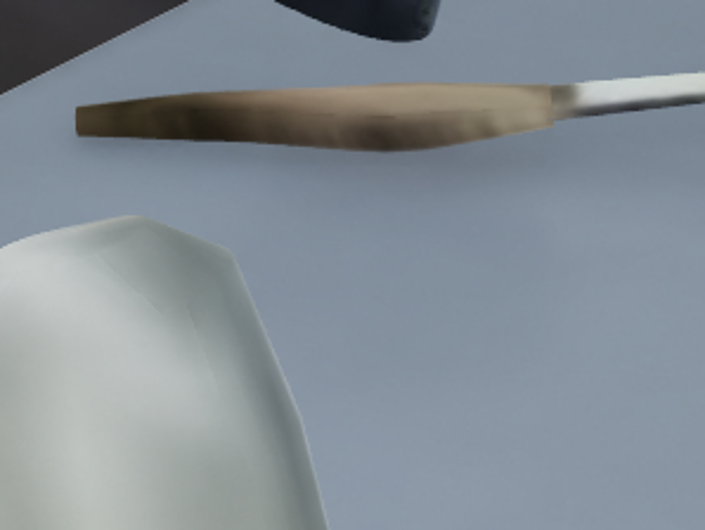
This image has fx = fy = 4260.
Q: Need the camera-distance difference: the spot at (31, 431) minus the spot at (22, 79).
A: Approximately -114.6 centimeters
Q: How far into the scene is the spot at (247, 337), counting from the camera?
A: Approximately 39.3 centimeters
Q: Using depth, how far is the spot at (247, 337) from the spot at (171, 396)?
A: Approximately 1.0 centimeters
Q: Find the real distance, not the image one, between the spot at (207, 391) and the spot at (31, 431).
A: Approximately 1.7 centimeters
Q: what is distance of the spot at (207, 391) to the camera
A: Approximately 38.7 centimeters
